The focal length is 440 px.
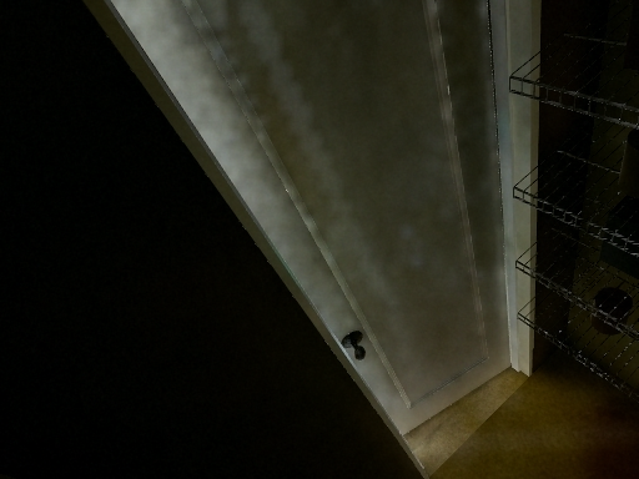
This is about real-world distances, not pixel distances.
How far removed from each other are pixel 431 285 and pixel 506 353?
2.524 feet

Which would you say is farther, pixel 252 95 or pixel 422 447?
pixel 422 447

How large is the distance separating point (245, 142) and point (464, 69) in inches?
18.36

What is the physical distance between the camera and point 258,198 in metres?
0.856

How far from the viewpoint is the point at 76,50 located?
1.398ft

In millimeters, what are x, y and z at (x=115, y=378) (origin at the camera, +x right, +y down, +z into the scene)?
(-302, 206, 645)

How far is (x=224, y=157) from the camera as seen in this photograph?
773 mm

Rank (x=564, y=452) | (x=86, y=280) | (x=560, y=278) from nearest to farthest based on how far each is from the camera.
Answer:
(x=86, y=280) → (x=560, y=278) → (x=564, y=452)

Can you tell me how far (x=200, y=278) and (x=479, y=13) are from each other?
695 millimetres

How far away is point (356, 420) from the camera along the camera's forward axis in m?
1.158

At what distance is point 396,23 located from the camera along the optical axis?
2.512 ft

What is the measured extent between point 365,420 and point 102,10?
110.2cm

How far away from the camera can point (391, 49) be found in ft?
2.597

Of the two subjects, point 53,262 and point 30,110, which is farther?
point 53,262

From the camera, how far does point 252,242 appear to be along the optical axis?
666 millimetres

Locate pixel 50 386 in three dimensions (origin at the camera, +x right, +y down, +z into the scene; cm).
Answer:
(-36.5, 19.9, 59.0)

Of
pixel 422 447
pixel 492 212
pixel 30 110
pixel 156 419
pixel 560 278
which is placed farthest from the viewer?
pixel 422 447

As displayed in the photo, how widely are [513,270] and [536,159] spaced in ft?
1.526

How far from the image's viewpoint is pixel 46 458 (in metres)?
0.646

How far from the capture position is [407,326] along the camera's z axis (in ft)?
4.564

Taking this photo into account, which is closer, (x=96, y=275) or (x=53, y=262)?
(x=53, y=262)

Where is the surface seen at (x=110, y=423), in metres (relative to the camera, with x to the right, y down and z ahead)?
(-0.327, 0.288, 0.682)

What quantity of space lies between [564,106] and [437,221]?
0.444 m
